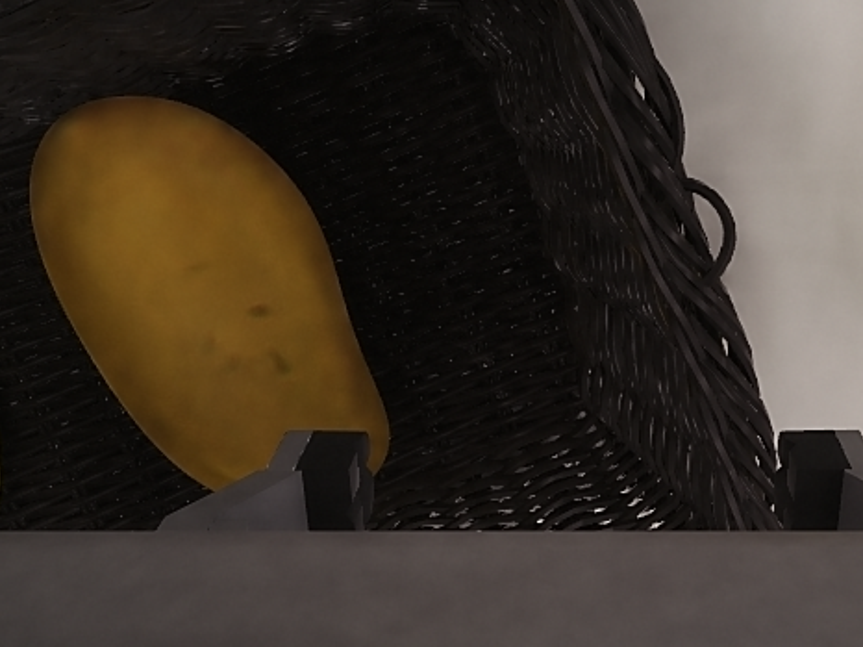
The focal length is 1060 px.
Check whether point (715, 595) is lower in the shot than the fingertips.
Yes.
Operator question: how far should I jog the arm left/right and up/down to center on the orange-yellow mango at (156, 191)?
Needs 9.5 cm left and 3.7 cm up to point at the orange-yellow mango at (156, 191).
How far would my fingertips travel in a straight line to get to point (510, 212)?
The fingertips are 11.6 cm from point (510, 212).
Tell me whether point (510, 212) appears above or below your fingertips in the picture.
Point (510, 212) appears above the fingertips in the picture.
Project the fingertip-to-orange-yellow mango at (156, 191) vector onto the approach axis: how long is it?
The orange-yellow mango at (156, 191) is 5.7 cm ahead.
